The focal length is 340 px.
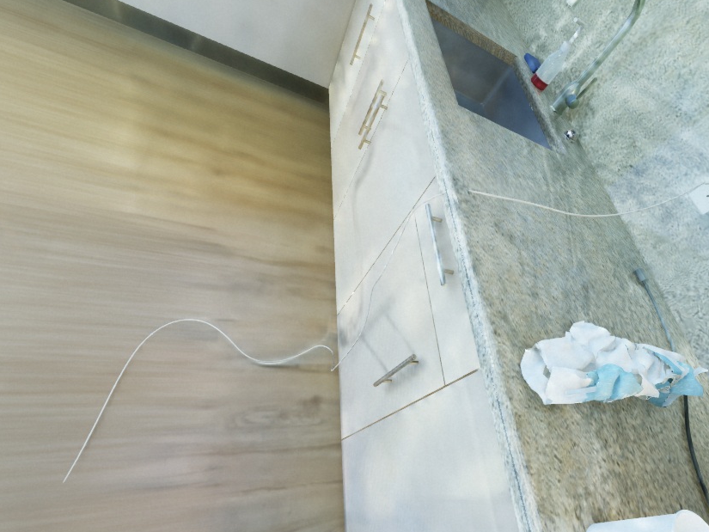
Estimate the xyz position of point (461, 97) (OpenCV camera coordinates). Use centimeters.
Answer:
(44.9, -64.2, 135.4)

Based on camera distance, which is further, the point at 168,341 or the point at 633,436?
the point at 168,341

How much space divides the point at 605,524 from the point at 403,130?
93.3 cm

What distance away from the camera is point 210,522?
914mm

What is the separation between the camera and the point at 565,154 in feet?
3.10

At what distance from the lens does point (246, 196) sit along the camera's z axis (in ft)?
5.21

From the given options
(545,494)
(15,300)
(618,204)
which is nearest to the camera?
(545,494)

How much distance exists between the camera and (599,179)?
0.95 meters

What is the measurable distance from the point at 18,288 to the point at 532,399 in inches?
53.07

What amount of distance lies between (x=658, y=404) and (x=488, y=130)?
2.196ft

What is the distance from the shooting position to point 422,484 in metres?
0.59

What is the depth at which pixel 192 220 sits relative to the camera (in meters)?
1.43

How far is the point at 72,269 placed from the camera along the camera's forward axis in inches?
47.21

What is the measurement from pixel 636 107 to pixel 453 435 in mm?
1029

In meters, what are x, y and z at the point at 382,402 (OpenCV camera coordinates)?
(0.083, 0.342, 0.808)

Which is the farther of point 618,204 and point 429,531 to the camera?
point 618,204

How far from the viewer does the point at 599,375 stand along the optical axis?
40.3 cm
